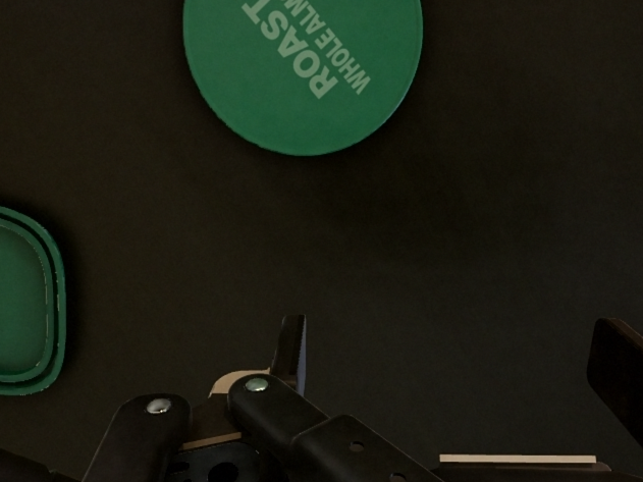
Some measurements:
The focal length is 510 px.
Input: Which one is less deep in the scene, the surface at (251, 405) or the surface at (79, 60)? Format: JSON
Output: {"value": "surface at (251, 405)"}
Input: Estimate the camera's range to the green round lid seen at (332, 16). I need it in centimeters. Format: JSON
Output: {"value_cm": 18.5}
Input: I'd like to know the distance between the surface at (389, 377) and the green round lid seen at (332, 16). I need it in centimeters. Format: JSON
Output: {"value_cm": 15.3}
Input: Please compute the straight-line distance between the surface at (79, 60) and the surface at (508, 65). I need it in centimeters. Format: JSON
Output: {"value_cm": 16.5}
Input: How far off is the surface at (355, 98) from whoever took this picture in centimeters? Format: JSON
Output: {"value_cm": 19.2}
